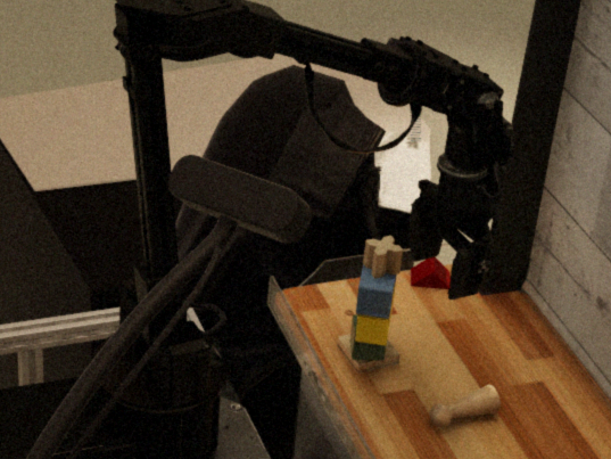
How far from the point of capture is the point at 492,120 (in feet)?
3.729

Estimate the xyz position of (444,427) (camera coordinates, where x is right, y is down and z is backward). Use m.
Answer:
(0.120, 0.171, -1.276)

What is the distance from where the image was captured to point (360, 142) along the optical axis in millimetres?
1709

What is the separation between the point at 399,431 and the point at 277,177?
430 mm

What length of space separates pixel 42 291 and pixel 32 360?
11.66 inches

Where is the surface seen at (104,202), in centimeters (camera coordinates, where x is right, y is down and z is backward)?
(-22.1, -3.0, -163.3)

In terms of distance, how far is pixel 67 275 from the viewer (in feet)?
5.131

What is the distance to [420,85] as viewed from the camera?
1.082 m

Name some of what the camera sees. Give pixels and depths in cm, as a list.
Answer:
- yellow block (373, 334): 129.2 cm
- blue arch block (380, 298): 127.2 cm
- square wooden block (362, 366): 132.7 cm

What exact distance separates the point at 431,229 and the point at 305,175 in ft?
1.323

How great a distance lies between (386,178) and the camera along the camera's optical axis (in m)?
1.710

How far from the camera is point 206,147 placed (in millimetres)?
1739

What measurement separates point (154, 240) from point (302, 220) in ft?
0.731

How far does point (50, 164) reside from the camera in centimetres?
168.3

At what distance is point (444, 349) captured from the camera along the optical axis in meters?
1.369

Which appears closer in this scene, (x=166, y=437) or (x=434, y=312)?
(x=166, y=437)

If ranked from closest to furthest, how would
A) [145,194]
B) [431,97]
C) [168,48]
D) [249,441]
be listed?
[168,48] → [145,194] → [431,97] → [249,441]

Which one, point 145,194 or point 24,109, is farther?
point 24,109
